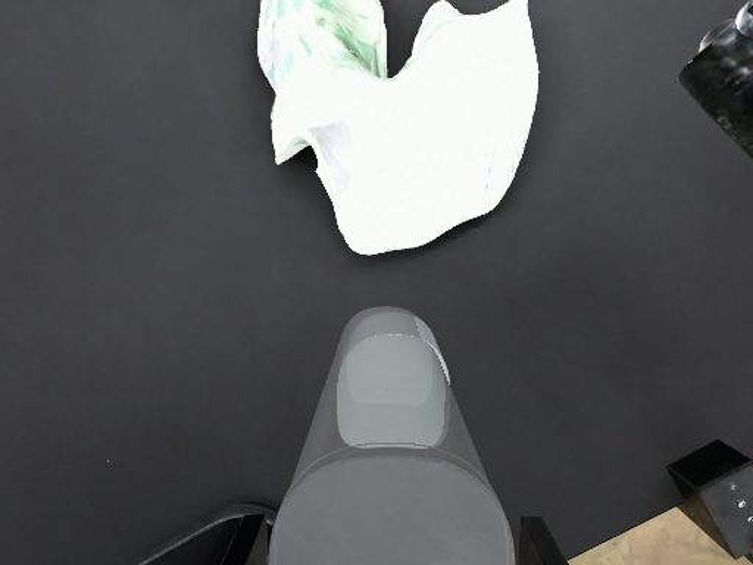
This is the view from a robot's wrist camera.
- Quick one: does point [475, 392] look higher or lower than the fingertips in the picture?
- Point [475, 392] is higher in the picture.
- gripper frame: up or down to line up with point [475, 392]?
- In the gripper's frame, the vertical direction toward point [475, 392] is down.
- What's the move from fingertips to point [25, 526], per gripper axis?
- 299 millimetres to the left, 140 millimetres down and 182 millimetres forward, gripper frame.
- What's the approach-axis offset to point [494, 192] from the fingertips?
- That'd be 157 millimetres.
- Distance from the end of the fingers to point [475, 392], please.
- About 197 millimetres.
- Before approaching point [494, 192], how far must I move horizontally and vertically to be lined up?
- I'd say 77 millimetres to the right and 131 millimetres up.
